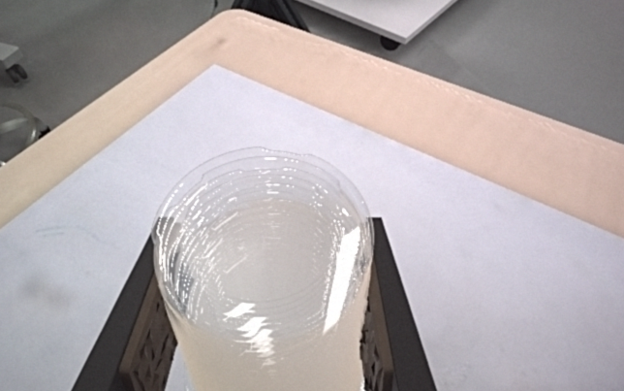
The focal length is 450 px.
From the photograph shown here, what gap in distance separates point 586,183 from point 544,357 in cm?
17.2

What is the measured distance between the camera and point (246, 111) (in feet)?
1.27

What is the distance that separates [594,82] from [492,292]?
1470 mm

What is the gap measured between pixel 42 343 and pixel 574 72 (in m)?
1.67

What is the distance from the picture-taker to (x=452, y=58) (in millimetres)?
1521

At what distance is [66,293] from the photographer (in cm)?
27.9

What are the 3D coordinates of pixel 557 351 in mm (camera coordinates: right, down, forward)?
(142, 90, 265)

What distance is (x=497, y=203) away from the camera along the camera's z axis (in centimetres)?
33.1

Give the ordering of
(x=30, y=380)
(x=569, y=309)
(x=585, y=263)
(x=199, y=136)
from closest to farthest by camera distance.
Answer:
1. (x=30, y=380)
2. (x=569, y=309)
3. (x=585, y=263)
4. (x=199, y=136)

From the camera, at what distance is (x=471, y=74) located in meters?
1.47

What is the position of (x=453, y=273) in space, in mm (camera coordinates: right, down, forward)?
(92, 50, 295)

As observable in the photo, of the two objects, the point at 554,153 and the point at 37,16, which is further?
the point at 37,16

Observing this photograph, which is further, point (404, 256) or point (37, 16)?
point (37, 16)

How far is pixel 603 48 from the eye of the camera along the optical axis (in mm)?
1571

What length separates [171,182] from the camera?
0.34 meters

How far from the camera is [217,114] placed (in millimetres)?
385

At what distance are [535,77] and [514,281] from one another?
1.39 m

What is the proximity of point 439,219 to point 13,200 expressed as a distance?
0.32 meters

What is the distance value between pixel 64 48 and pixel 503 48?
1517mm

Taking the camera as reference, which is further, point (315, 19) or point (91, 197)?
point (315, 19)

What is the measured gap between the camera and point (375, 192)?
335mm

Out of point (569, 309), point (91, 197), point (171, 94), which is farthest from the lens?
point (171, 94)

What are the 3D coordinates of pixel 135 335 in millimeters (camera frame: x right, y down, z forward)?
(-36, 29, 92)
